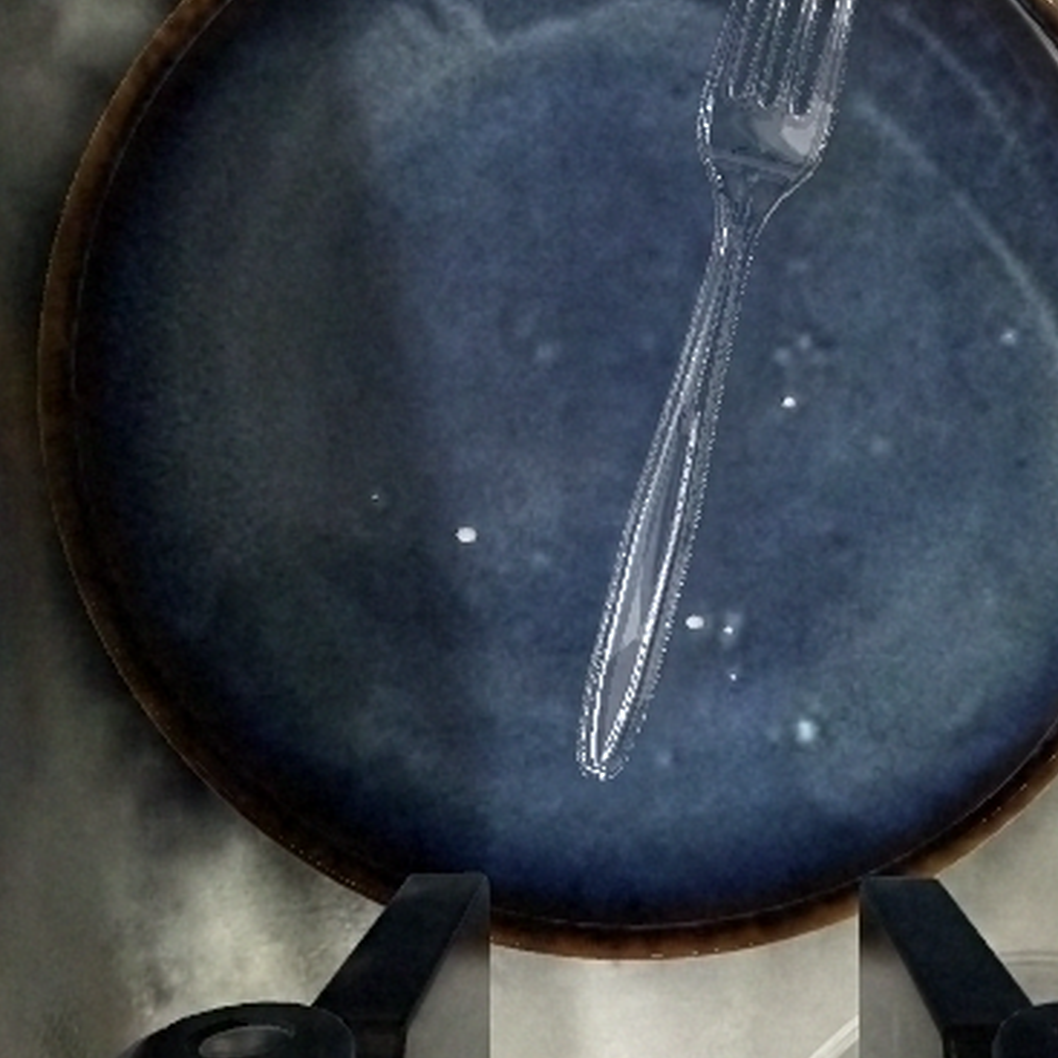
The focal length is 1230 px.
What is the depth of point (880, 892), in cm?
10.4
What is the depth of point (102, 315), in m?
0.227
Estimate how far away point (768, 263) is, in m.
0.247
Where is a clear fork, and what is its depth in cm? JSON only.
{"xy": [652, 566], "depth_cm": 22.9}
